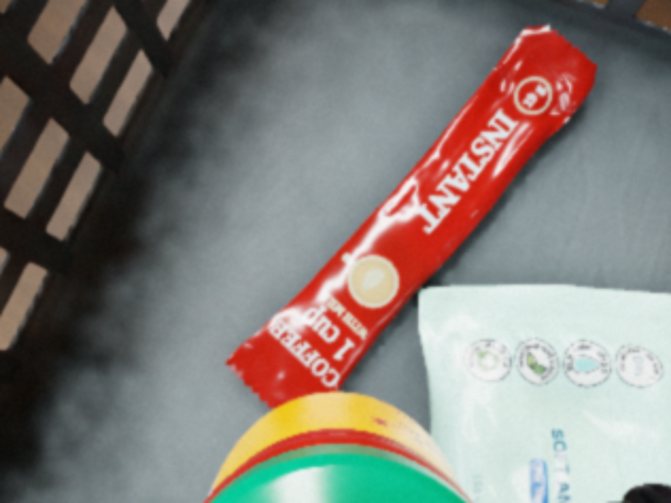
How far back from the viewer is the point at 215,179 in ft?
0.806

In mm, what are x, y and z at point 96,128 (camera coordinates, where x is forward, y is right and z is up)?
(211, -70, 36)

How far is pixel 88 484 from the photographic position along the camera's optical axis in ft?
0.735

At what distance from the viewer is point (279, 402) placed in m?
0.223

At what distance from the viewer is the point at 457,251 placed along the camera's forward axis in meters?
0.240

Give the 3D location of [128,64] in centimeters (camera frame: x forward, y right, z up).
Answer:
(21.6, -6.2, 5.6)

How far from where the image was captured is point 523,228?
0.795ft

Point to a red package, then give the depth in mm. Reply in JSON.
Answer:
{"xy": [340, 296], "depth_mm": 224}

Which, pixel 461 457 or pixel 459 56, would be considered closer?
pixel 461 457

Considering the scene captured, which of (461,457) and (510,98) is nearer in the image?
(461,457)

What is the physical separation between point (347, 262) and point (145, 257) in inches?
2.69

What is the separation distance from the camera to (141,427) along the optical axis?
0.747 feet

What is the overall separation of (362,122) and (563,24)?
7.7cm

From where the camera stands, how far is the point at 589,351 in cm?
21.1

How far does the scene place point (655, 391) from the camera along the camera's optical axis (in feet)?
0.678

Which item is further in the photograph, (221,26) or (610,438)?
(221,26)

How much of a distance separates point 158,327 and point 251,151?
6.7cm

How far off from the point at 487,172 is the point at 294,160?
0.065 m
